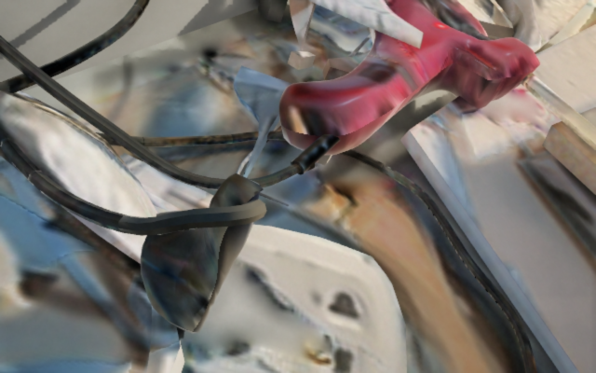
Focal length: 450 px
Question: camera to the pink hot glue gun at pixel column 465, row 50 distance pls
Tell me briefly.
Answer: That's 19.3 centimeters.

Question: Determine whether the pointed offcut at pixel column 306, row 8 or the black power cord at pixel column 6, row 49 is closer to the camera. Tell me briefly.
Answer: It looks like the black power cord is nearer.

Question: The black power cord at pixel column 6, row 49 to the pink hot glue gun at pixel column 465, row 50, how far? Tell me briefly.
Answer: Close to 16.7 centimeters.

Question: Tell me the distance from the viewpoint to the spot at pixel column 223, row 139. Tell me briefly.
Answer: I'd estimate 18.2 centimeters.

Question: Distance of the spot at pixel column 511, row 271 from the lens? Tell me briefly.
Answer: 16.6 centimeters from the camera.

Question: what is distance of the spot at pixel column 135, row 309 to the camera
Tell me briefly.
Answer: Looks like 11.8 centimeters.

